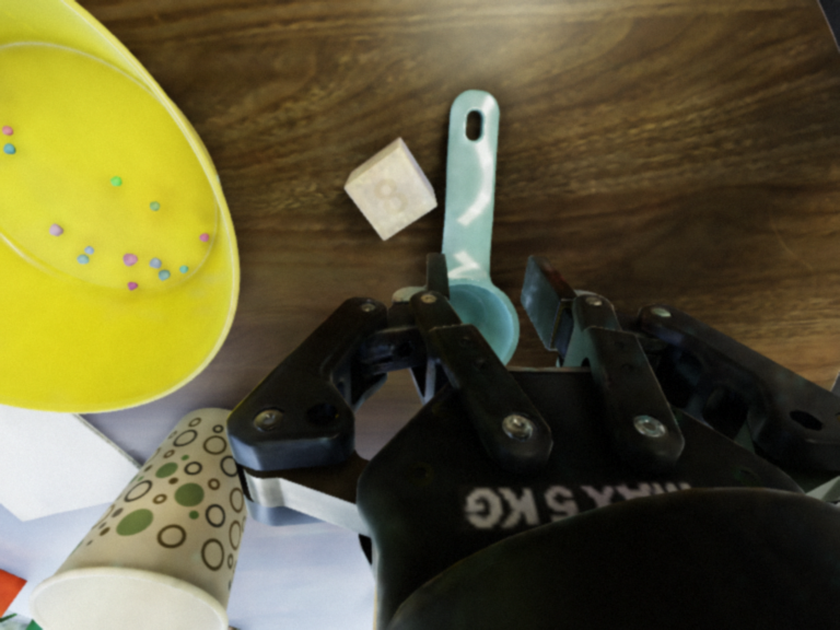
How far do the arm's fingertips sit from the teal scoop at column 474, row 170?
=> 55 millimeters
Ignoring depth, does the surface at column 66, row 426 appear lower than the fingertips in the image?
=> yes
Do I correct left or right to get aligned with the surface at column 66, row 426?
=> left
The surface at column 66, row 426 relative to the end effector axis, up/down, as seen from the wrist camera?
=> down by 134 millimeters
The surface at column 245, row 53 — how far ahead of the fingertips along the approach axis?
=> 58 millimeters
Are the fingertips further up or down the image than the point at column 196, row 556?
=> up
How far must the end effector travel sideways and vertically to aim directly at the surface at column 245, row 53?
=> left by 99 millimeters and up by 80 millimeters
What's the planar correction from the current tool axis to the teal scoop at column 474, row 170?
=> right by 1 millimeter and up by 33 millimeters
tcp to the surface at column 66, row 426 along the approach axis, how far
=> 57 millimeters
